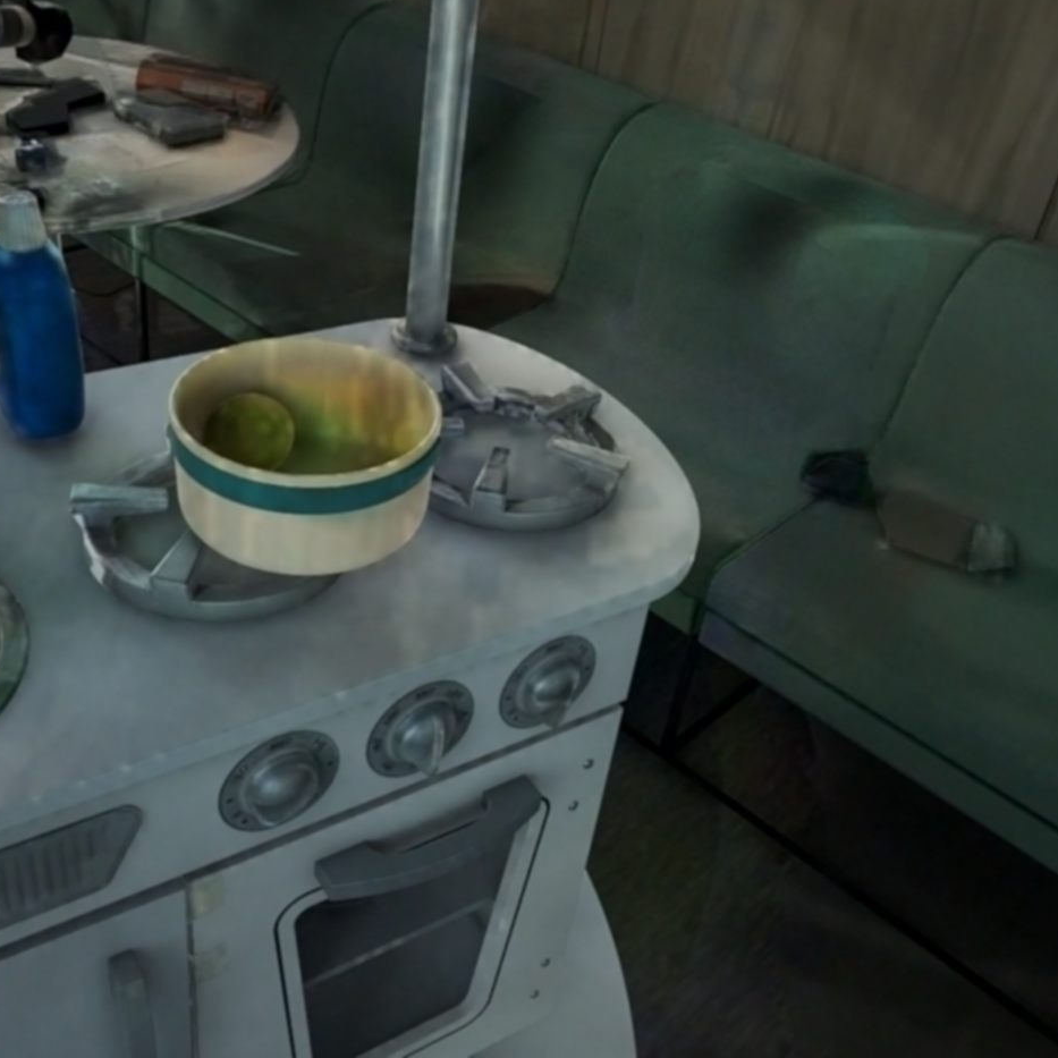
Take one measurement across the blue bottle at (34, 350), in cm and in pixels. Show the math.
Real size ~ 9.9 cm
Edge pixels: (22, 252), (45, 438)
Size in the image = sqrt((45 - 22)**2 + (438 - 252)**2) = 187 px
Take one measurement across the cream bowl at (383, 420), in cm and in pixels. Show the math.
Real size ~ 11.6 cm
Edge pixels: (174, 455), (439, 455)
Size in the image = 439 - 174 = 265 px
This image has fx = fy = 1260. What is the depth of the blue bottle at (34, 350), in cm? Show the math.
Distance = focal length * real size / size in the image = 1260 * 9.9 / 187 = 66.7 cm
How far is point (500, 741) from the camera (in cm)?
64.9
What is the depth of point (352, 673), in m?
0.561
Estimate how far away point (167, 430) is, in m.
0.660
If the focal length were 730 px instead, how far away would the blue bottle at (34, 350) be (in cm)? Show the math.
Distance = focal length * real size / size in the image = 730 * 9.9 / 187 = 38.6 cm
